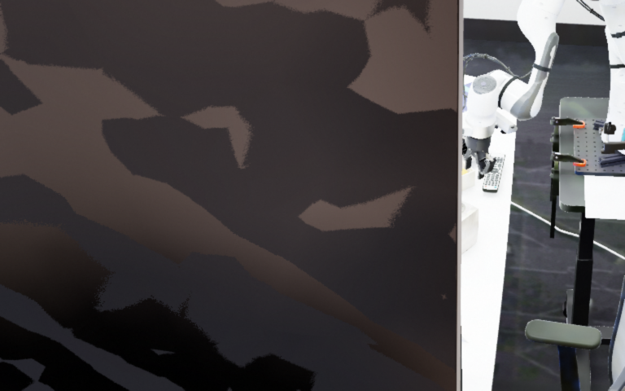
Relative to the camera, is the chair located at (574, 336) farther off than the spot at pixel (579, 316)?

nope

From the camera, how far is the spot at pixel (528, 104) (m)? Just the number.

4.03

Where along the depth axis is the spot at pixel (430, 168), counting from the camera (m)? Just the number.

2.40

What is the direct line distance between the spot at pixel (94, 123) and the chair located at (574, 336) (m)? Just the number.

1.93

Looking at this photo, is the spot at pixel (344, 161) farther from the camera than the spot at pixel (538, 160)?

nope

The spot at pixel (94, 123) is how far from the camera (m)? Just the number.

2.59

Tell me the distance between the camera and the spot at pixel (65, 272). I need it in m. Just the number.

2.83

How far is the spot at pixel (538, 160) away from the spot at pixel (344, 161) (m)? Just the number.

3.66

